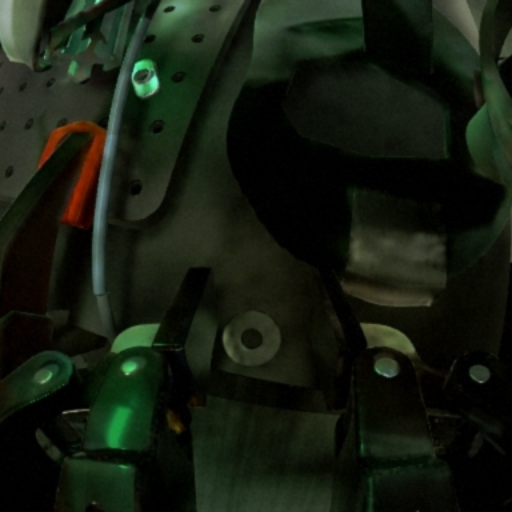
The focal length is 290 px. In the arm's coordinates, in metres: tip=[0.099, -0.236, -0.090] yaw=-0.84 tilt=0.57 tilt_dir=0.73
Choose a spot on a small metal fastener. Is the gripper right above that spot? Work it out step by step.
Small metal fastener: pixel (144, 67)
Going straight down, the gripper lands at: (262, 293)
Offset right in the image ≈ -0.051 m
Offset up in the image ≈ 0.093 m
Image right, in the arm's axes = (cos(yaw), sin(yaw)) = (cos(-0.84), sin(-0.84)) = (0.667, -0.745)
Image up, in the arm's axes = (-sin(yaw), cos(yaw)) = (0.745, 0.667)
Move = offset right * image right + offset up * image up = -0.051 * (0.667, -0.745) + 0.093 * (0.745, 0.667) = (0.035, 0.100) m
New position = tip + move = (0.099, -0.236) + (0.035, 0.100) = (0.134, -0.136) m
Length of the move = sqrt(0.035^2 + 0.100^2) = 0.106 m
Lined up (within 0.02 m)? 0.106 >= 0.02, so no
